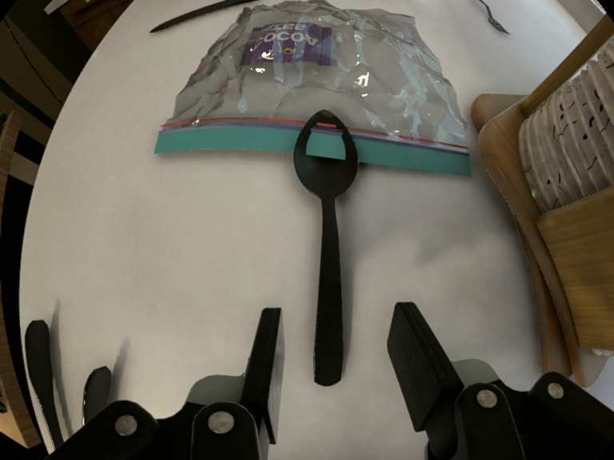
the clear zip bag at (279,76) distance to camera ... 12.2 cm
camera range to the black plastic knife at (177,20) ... 16.2 cm
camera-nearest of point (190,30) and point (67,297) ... Point (67,297)
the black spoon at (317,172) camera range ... 12.5 cm
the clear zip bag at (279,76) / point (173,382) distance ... 17.7 cm
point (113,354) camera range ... 10.9 cm
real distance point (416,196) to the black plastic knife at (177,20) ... 25.8 cm
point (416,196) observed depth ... 12.7 cm
